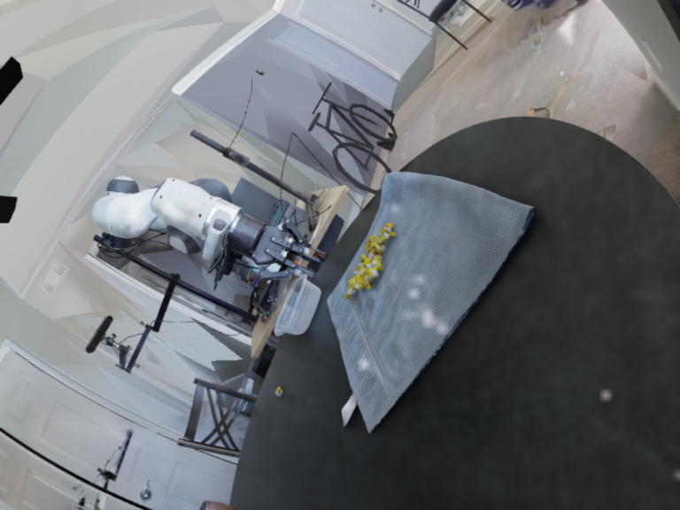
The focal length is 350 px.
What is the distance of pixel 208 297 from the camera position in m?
1.42

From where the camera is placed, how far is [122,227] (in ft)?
2.46

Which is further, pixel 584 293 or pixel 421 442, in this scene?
pixel 421 442

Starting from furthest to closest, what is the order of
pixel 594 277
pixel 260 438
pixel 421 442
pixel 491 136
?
pixel 260 438, pixel 491 136, pixel 421 442, pixel 594 277

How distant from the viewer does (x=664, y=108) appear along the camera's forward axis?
0.81 meters

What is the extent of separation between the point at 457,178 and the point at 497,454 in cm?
40.2

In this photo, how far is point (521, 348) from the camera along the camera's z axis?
268 millimetres

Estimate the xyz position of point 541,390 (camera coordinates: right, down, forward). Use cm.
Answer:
(15.5, 10.4, 22.9)

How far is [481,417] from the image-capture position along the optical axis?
10.61 inches

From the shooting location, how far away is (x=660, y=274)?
17.3cm

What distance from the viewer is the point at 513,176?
1.264ft

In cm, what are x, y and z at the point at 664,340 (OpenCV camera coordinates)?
(20.5, 5.4, 15.3)

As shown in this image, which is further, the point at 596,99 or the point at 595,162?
the point at 596,99

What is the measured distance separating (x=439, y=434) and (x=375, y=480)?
107 millimetres

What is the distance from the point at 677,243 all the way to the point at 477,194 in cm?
27.2

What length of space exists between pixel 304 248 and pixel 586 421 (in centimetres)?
57.3

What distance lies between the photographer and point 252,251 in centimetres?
65.5

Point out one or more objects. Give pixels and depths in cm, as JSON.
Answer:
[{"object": "clear bowl", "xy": [306, 305], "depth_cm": 84.3}, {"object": "towel", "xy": [433, 268], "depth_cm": 45.7}, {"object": "chair", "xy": [201, 386], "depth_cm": 165.7}]
